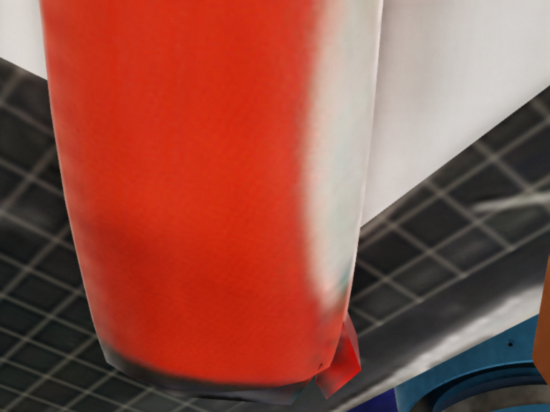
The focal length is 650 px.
Query: Tell me which of the point at <341, 173> and the point at <25, 388> sits nearer to the lens.
Result: the point at <341, 173>
Query: distance from camera to the red utility cutter near <256, 257>? No need to be exact.
Result: approx. 9 cm
Query: In this picture, how far from the camera is the point at <422, 99>? No need to be exact.
Result: approx. 9 cm
